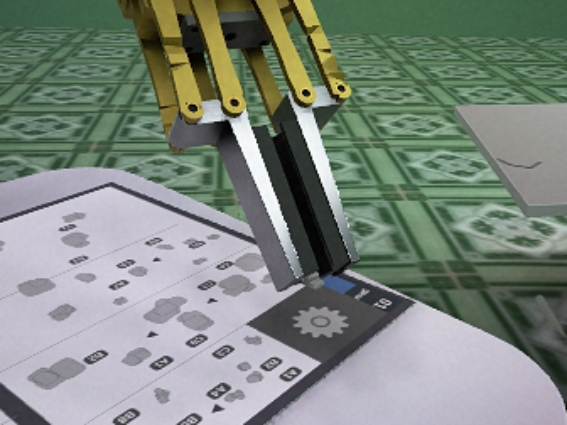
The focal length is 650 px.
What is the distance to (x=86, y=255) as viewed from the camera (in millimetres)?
397

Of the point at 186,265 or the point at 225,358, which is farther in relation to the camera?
the point at 186,265

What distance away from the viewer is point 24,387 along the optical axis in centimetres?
28.6

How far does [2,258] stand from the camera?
0.392 metres

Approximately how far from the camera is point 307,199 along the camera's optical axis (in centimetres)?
27.5

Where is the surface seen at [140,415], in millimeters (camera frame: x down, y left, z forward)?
(85, 59, 271)

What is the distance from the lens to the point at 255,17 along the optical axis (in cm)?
29.8

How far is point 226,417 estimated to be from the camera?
0.271m

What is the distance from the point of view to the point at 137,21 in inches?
11.59

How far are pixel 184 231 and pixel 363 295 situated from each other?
134 mm

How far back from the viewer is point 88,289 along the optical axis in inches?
14.24

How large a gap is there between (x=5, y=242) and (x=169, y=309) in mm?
136

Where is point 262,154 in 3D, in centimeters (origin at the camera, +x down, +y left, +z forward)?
(-2.4, 0.9, 27.4)

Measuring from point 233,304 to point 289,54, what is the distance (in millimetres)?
136

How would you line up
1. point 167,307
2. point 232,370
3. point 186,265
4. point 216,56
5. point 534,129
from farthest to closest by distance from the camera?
1. point 534,129
2. point 186,265
3. point 167,307
4. point 232,370
5. point 216,56

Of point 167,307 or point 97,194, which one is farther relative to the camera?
point 97,194

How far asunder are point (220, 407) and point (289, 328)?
66mm

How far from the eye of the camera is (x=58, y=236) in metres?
0.419

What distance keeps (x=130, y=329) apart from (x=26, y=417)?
0.070 m

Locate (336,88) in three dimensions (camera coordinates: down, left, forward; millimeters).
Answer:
(-56, -24, 293)

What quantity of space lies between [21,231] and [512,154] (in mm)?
481

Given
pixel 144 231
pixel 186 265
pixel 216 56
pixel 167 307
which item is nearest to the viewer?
pixel 216 56

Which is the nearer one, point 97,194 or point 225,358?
point 225,358
